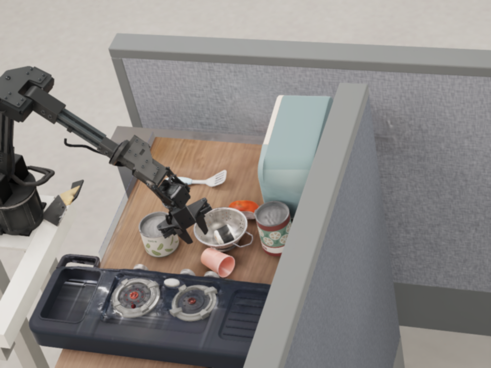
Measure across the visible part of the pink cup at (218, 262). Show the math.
Actual span: about 6.2 cm
Endpoints: (201, 254), (232, 269)
Span in pixels = sqrt((232 - 201)^2 + (269 - 254)^2) = 34 px
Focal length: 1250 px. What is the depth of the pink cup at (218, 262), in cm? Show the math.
Distance from the camera = focal length * actual span / span in pixels = 1250 * 6.2 / 34 = 227.9 cm
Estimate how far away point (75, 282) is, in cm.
225.7
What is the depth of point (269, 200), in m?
2.23
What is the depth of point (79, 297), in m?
2.23
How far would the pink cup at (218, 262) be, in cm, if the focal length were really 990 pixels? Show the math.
Distance from the camera = focal length * actual span / span in pixels = 990 * 6.2 / 34 = 180.5 cm
